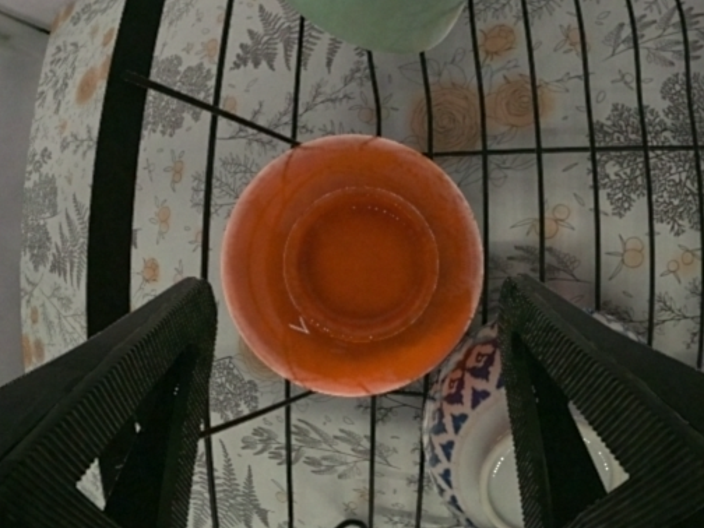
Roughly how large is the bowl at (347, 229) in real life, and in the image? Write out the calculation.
Physical size: about 9.7 cm
Edge pixels: (259, 357), (444, 173)
Size in pixels = sqrt((444 - 259)^2 + (357 - 173)^2) = 261 px
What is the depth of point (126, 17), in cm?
11.4
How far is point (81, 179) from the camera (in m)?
0.360
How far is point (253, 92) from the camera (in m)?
0.287
